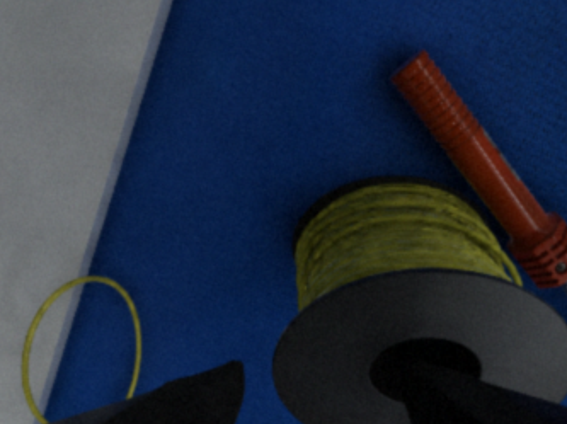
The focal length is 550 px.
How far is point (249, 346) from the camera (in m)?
0.276
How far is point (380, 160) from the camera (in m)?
0.236
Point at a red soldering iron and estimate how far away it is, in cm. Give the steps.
Location: (523, 222)
Opposite edges: (509, 248), (556, 212)
Size in pixels = √((556 - 509)² + (248 - 212)²) = 59 px
True size ≈ 2.4 cm
Distance from the camera = focal length · true size / size in pixels = 550 · 2.4 / 59 = 22.4 cm
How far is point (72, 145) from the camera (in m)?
0.217
